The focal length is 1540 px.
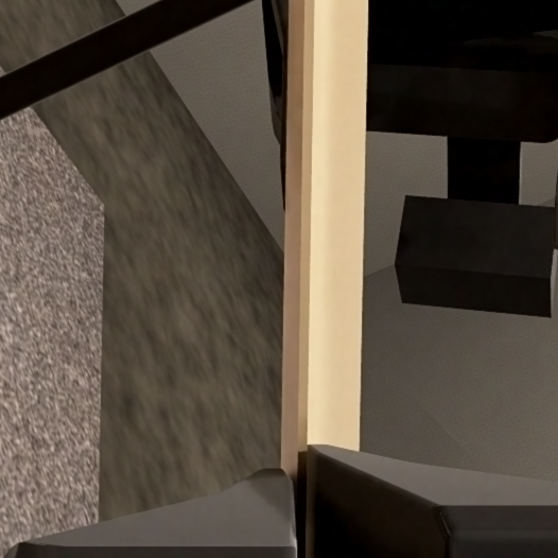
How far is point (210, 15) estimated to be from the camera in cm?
114.9

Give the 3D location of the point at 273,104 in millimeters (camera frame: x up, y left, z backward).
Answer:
(43, 1, -374)

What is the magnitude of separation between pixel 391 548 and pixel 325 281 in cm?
13.3

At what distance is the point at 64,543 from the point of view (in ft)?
0.334

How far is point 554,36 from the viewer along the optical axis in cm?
37.9

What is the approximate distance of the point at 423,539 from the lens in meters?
0.104

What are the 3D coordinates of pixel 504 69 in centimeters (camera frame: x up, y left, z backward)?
(5.0, -5.4, -36.8)

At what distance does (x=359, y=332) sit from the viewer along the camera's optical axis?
27.8 centimetres

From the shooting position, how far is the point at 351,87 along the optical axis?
257 millimetres

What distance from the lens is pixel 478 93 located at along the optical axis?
37.3 cm

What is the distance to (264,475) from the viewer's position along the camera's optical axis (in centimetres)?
16.2

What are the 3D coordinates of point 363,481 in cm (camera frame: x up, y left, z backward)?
(-1.6, -0.7, -12.8)

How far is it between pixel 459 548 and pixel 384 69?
28.6 cm

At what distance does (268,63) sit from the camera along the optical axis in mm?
375
